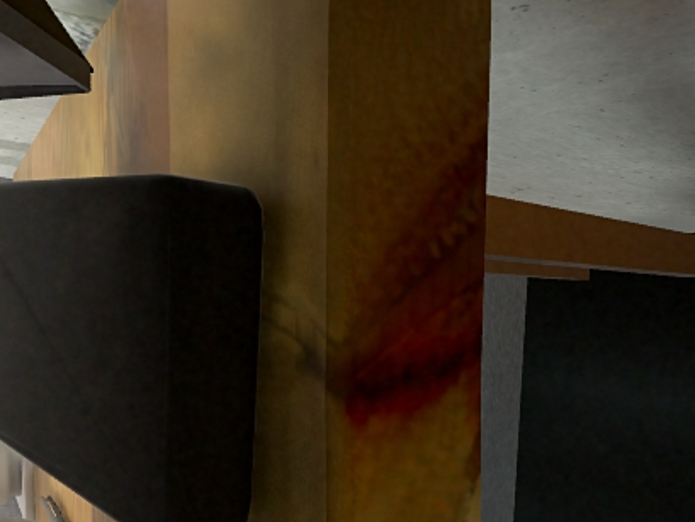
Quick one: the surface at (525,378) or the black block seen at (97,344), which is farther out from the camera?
The surface at (525,378).
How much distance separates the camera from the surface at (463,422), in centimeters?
12.1 cm.
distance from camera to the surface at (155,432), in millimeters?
121 mm.
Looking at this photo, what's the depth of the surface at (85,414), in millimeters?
142 mm.
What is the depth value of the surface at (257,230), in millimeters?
125 mm.
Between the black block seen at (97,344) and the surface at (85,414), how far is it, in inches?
0.8 in.
